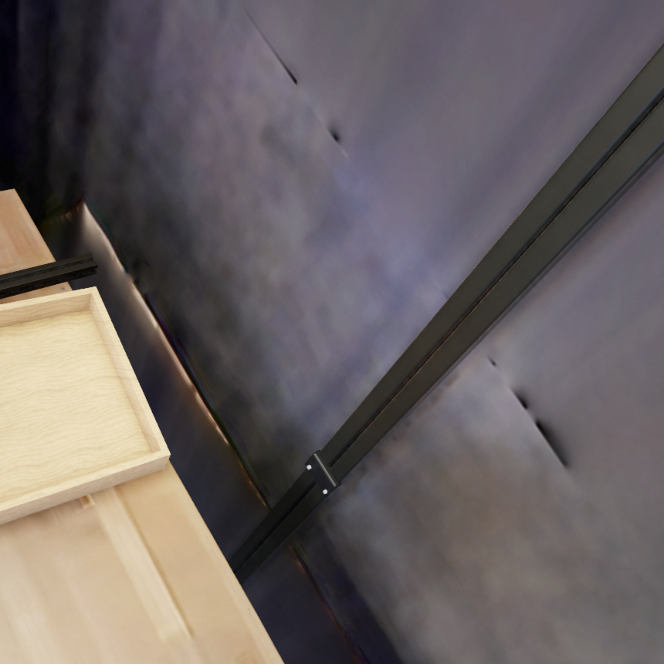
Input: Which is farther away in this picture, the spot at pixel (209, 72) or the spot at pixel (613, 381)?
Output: spot at pixel (209, 72)
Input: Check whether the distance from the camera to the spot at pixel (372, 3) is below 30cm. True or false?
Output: false
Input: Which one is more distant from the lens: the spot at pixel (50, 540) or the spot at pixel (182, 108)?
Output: spot at pixel (182, 108)
